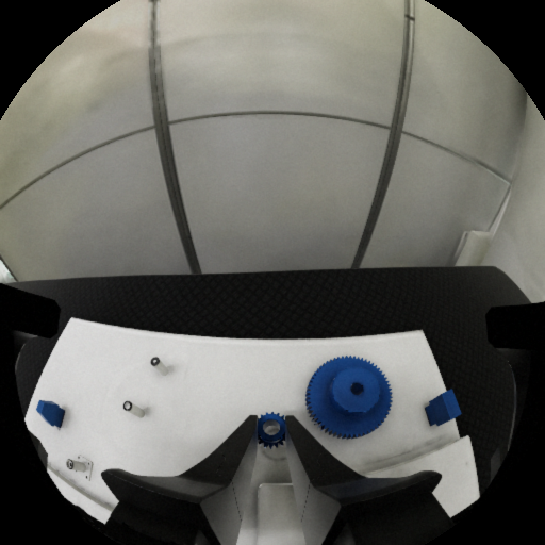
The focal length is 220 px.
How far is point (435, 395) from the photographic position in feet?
0.386

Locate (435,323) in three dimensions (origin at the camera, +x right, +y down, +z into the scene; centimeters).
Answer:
(17.6, 5.5, 18.1)

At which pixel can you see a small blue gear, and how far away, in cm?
[280,422], 9.0 cm

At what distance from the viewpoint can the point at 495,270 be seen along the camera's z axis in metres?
0.246

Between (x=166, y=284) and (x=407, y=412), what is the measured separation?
265 mm

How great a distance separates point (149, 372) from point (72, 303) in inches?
7.07

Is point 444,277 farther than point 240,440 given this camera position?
Yes

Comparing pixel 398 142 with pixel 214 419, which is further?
pixel 398 142

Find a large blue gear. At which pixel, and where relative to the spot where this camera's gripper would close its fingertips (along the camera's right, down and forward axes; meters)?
(345, 412), offset (0.047, 0.008, 0.015)

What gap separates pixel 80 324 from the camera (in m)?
0.167

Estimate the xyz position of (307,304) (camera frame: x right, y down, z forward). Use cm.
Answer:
(3.4, 3.2, 20.8)

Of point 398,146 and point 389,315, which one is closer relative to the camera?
point 389,315

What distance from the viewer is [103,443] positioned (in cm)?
8.6

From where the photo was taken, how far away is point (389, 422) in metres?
0.110

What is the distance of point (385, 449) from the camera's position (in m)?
0.094

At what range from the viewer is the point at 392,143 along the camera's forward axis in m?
0.736

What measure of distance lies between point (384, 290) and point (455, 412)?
15.7cm

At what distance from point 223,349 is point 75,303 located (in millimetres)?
224

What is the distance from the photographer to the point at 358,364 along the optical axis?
13.9 centimetres
